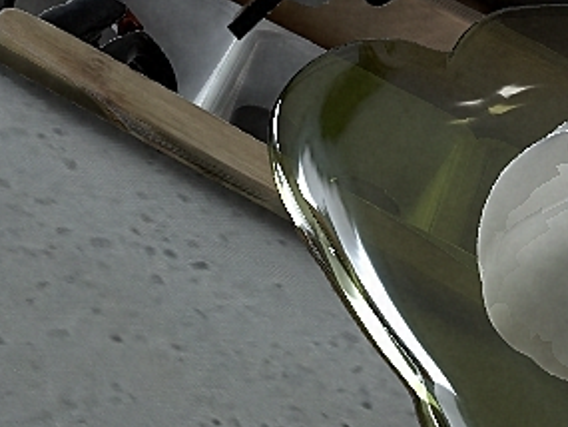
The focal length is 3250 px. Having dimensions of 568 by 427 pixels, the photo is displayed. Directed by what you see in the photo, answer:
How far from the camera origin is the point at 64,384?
2.505 feet

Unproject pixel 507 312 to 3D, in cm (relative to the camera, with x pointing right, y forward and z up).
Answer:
(4.2, 61.2, -1.9)

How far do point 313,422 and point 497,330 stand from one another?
0.181 m

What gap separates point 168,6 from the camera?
4.068 ft

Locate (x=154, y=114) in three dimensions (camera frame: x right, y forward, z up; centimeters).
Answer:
(-3.5, 87.4, 2.7)

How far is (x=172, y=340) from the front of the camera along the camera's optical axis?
0.800 metres

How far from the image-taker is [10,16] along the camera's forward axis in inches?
34.90

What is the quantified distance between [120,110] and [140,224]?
0.142 ft

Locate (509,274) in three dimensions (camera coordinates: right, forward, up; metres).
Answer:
(0.042, 0.608, -0.011)

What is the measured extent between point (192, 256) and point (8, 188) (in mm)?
51

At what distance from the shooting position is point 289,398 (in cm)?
80.1

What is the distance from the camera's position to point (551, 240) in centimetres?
60.0

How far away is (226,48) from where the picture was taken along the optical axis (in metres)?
1.236

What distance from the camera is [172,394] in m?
0.780

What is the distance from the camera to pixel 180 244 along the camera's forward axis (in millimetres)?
840
